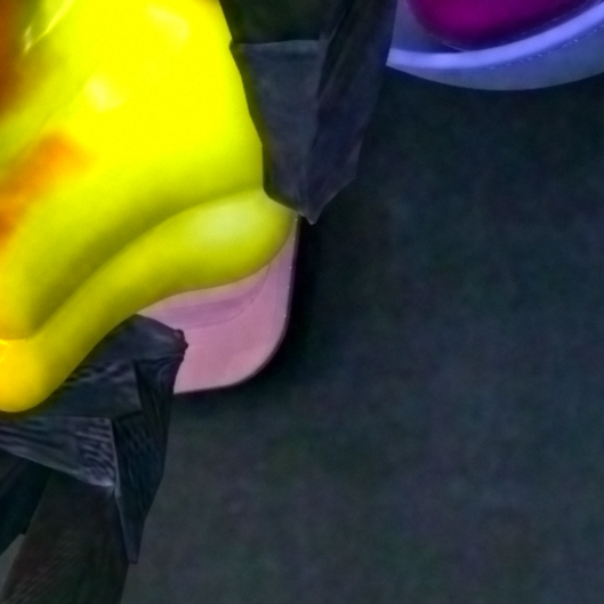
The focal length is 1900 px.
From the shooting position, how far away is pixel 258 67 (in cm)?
19.9

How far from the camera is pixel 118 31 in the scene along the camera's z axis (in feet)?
0.69

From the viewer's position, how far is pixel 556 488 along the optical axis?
0.41 metres

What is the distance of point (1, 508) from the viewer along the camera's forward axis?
24.2 centimetres

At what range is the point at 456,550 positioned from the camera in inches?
16.56

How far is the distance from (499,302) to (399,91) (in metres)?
0.06

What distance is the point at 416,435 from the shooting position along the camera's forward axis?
0.43 meters

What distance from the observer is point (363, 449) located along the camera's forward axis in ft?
1.44

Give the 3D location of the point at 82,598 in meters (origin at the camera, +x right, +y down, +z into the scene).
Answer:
(-0.026, 0.035, 0.227)

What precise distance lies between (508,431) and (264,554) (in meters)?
0.07

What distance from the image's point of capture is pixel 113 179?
21.0cm

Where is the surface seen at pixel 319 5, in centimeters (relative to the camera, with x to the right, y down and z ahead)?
(0.2, -3.0, 18.9)

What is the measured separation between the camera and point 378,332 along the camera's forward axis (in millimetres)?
442

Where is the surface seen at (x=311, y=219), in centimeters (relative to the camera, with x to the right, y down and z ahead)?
(0.1, -0.9, 21.6)
